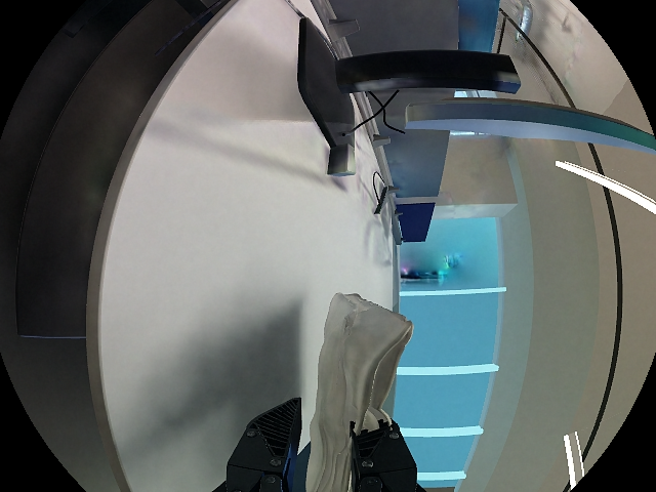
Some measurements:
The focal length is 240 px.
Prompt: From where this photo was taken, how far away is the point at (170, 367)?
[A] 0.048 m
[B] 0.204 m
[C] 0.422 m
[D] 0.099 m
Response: [D]

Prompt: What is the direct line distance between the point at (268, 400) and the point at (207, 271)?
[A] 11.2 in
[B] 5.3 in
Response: [B]

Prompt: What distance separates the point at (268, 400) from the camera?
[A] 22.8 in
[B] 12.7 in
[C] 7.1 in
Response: [C]

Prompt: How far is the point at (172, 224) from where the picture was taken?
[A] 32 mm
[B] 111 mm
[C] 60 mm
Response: [B]

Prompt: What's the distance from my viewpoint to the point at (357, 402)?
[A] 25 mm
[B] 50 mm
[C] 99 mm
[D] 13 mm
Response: [C]

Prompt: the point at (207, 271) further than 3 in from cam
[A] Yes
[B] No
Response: [A]

